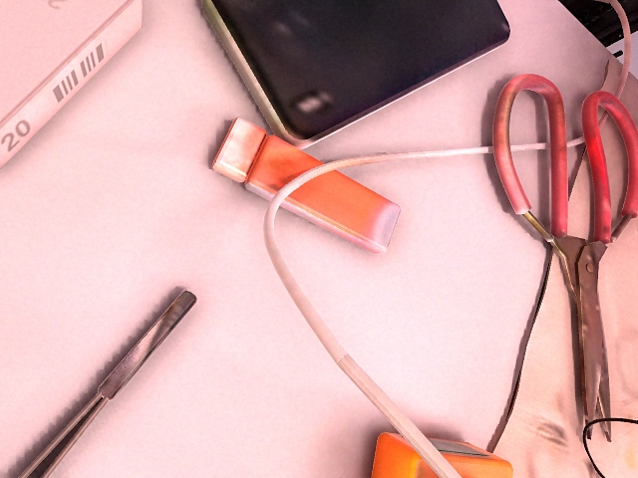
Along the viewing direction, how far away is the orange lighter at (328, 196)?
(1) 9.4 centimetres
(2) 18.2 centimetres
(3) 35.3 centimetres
2

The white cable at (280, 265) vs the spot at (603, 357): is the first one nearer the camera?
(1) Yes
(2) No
1

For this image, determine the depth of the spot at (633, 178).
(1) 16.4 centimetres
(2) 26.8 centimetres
2

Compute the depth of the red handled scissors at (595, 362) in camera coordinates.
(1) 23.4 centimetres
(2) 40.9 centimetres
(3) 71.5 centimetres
1

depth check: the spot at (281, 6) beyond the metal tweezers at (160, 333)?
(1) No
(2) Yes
2

